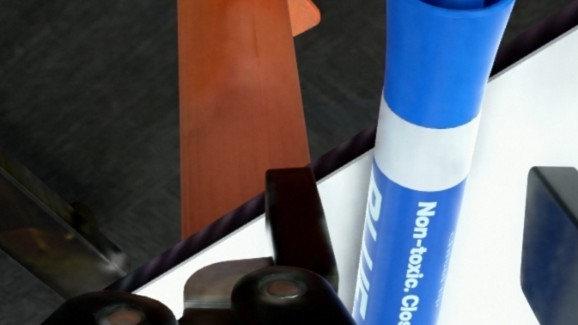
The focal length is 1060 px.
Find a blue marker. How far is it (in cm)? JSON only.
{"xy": [412, 168], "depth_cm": 16.9}
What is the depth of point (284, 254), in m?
0.136
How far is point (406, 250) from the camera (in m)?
0.181
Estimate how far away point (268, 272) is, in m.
0.125
